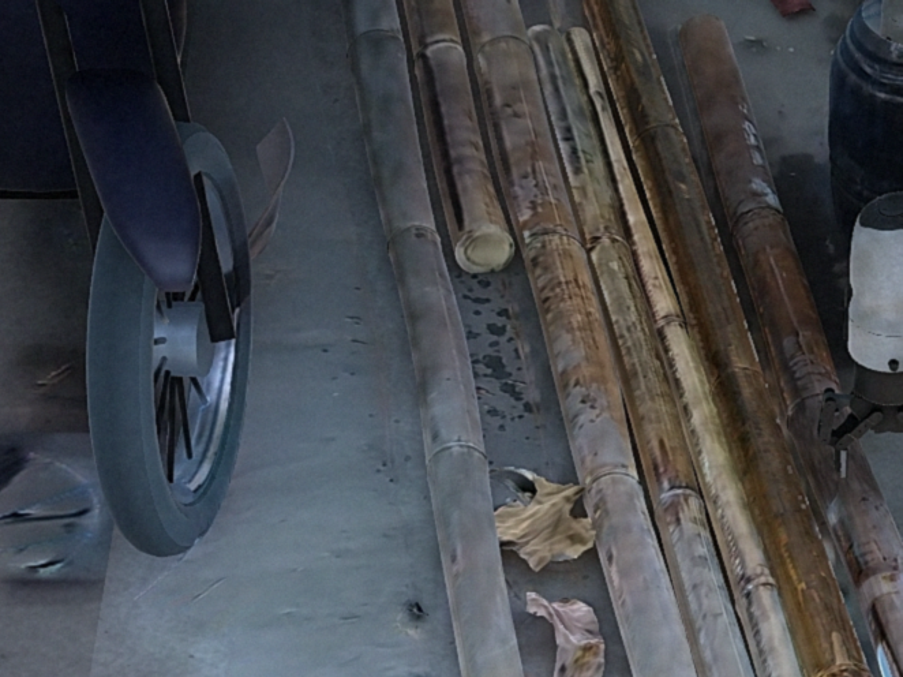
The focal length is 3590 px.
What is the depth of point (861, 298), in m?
3.68
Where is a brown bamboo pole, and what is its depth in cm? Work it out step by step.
Position in the image: (716, 321)
Endpoints: (712, 403), (767, 384)
Apparent span = sqrt((767 - 712)**2 + (403 - 384)**2) = 58 px
Real span ~ 7.4 cm
Depth = focal length * real span / apparent span = 3590 * 7.4 / 58 = 458.0 cm
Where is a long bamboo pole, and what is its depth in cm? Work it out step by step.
Position in the image: (555, 258)
Endpoints: (559, 402), (619, 386)
Apparent span = sqrt((619 - 559)**2 + (402 - 386)**2) = 62 px
Real span ~ 7.8 cm
Depth = focal length * real span / apparent span = 3590 * 7.8 / 62 = 451.6 cm
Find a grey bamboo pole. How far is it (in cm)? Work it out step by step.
Position in the image: (389, 152)
Endpoints: (418, 397), (474, 387)
Apparent span = sqrt((474 - 418)**2 + (397 - 387)**2) = 57 px
Real span ~ 7.2 cm
Depth = focal length * real span / apparent span = 3590 * 7.2 / 57 = 453.5 cm
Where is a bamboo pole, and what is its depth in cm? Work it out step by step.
Position in the image: (644, 355)
Endpoints: (628, 415), (676, 401)
Apparent span = sqrt((676 - 628)**2 + (415 - 401)**2) = 50 px
Real span ~ 6.2 cm
Depth = focal length * real span / apparent span = 3590 * 6.2 / 50 = 445.2 cm
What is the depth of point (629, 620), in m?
4.17
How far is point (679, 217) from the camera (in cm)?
475.8
